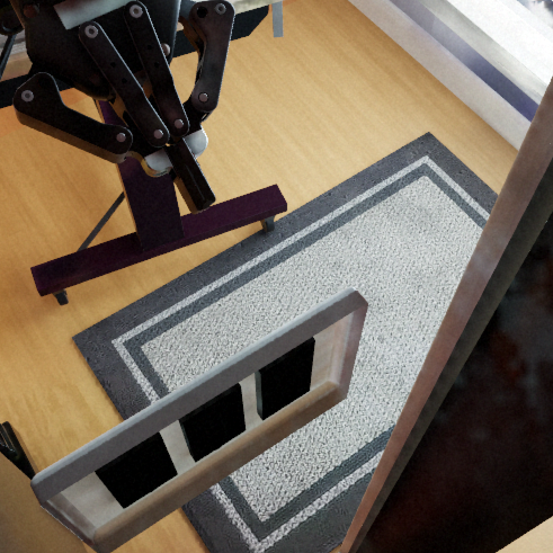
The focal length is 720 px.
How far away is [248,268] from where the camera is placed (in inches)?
70.62

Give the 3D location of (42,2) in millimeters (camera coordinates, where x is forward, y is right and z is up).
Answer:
(364, -115, 134)

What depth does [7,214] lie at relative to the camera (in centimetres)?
188.9

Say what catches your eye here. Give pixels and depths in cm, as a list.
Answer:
- switch plate [104,502]: 37.9 cm

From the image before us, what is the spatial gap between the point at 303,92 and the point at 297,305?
70.6 cm

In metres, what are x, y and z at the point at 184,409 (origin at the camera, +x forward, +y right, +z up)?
(0.316, -0.041, -0.059)

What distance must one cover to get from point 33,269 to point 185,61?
0.872 m

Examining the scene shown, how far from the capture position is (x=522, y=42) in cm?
186.4

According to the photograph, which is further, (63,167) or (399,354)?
(63,167)

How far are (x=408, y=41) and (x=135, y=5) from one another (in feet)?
6.337

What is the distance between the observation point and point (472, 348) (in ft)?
1.928

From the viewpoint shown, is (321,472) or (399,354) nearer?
(321,472)

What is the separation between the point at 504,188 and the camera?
15.85 inches

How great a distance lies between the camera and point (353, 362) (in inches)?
16.00

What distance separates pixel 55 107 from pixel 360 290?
1439 millimetres

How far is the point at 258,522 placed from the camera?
57.85 inches

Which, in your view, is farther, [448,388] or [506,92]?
[506,92]

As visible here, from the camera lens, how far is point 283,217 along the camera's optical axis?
6.147 feet
